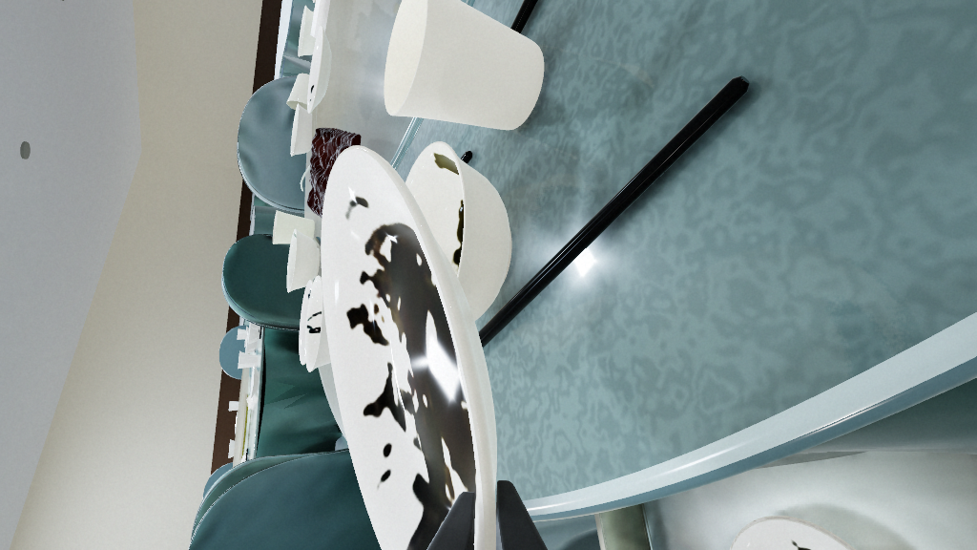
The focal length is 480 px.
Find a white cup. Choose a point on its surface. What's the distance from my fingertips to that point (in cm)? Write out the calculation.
Where the fingertips would meet: at (485, 508), depth ≈ 10.5 cm
White cup: at (423, 74), depth ≈ 22.4 cm
Forward = object depth - fingertip depth = 22.4 - 10.5 = 11.9 cm
Right of the fingertips ≈ -3.0 cm
Down from the fingertips ≈ -14.6 cm
Total distance = √(forward² + right² + down²) = √(11.9² + (-3.0)² + (-14.6)²) = 19.1 cm
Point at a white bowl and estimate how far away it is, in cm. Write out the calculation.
Pixel: (297, 279)
Opposite edges: (300, 288), (306, 236)
Apparent size = √((306 - 300)² + (288 - 236)²) = 52 px
True size ≈ 9.4 cm
Distance from the camera = focal length × true size / apparent size = 480 × 9.4 / 52 = 86.8 cm
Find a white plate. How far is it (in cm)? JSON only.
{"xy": [389, 417], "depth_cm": 19.2}
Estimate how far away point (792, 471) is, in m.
0.419
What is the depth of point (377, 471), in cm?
18.8
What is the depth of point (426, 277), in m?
0.144
